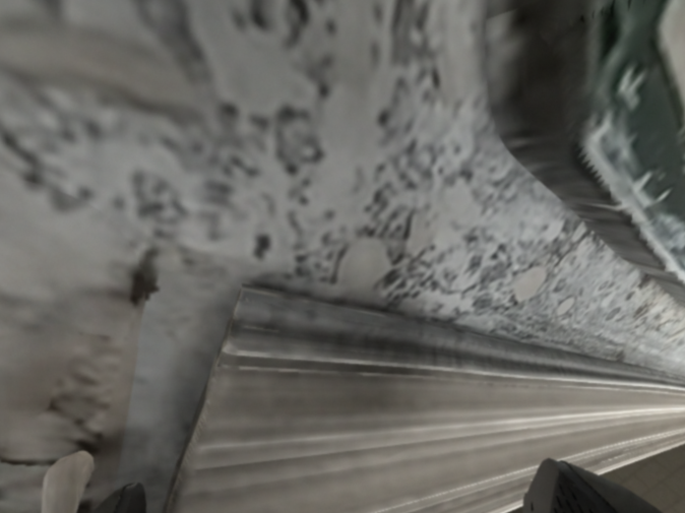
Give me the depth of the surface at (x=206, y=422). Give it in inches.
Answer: 2 in.
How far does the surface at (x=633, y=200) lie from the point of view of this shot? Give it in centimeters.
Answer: 7 cm.
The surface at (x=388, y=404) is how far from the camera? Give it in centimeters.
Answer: 8 cm.
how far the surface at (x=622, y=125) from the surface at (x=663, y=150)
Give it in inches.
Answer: 1 in.
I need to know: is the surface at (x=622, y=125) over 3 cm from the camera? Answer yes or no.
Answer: Yes.
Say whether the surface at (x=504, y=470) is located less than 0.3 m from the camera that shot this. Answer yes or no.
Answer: Yes.
